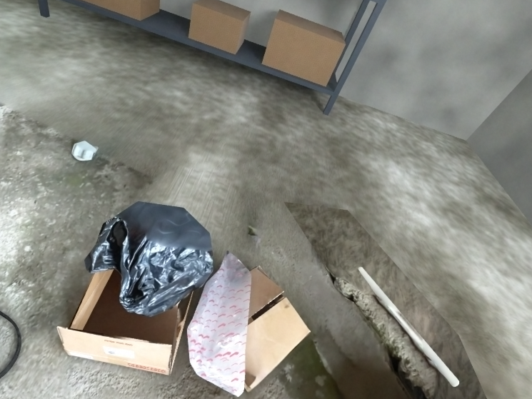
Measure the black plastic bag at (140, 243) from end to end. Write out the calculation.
Physical span: about 29.5 cm
Opposite edges: (114, 216), (188, 292)
Span in the image = sqrt((188 - 114)^2 + (292 - 216)^2) = 106 px
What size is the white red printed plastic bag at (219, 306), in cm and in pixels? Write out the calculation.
Physical span: about 33.8 cm
Opposite edges: (214, 383), (222, 262)
Span in the image = sqrt((222 - 214)^2 + (383 - 262)^2) = 121 px
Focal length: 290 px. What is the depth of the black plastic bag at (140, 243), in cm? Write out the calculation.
Depth = focal length * physical span / span in the image = 290 * 29.5 / 106 = 80.7 cm
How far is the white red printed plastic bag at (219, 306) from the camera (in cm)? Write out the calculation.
Depth = focal length * physical span / span in the image = 290 * 33.8 / 121 = 81.0 cm
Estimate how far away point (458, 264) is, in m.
1.432
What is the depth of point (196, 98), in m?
1.874
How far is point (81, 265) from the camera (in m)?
0.918
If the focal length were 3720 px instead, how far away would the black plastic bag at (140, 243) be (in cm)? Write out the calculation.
Depth = focal length * physical span / span in the image = 3720 * 29.5 / 106 = 1035.3 cm
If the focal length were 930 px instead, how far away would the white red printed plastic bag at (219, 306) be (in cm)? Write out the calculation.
Depth = focal length * physical span / span in the image = 930 * 33.8 / 121 = 259.8 cm
